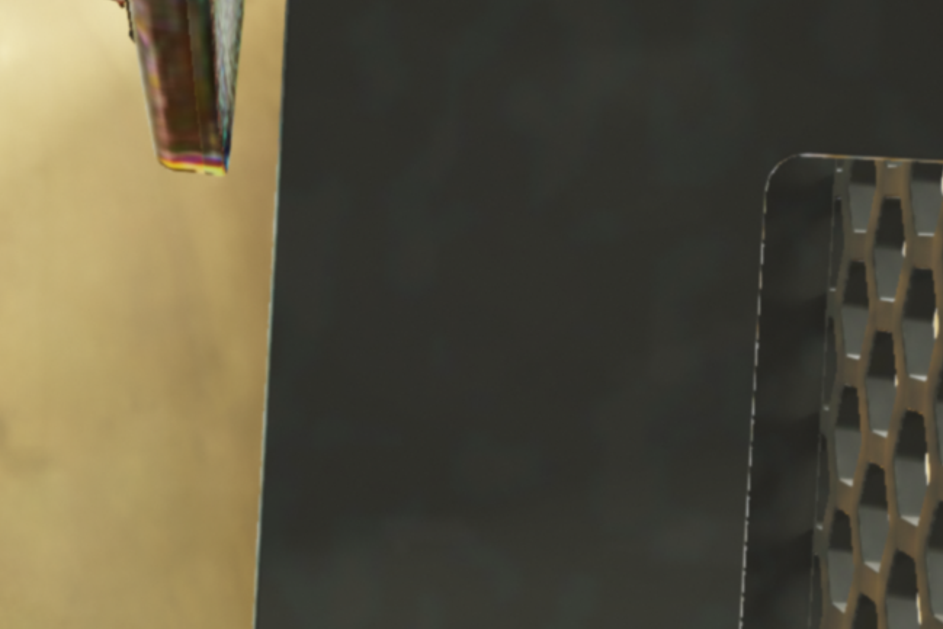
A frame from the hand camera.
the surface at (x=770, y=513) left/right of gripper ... Right.
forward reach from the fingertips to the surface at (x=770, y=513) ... 10.7 cm.
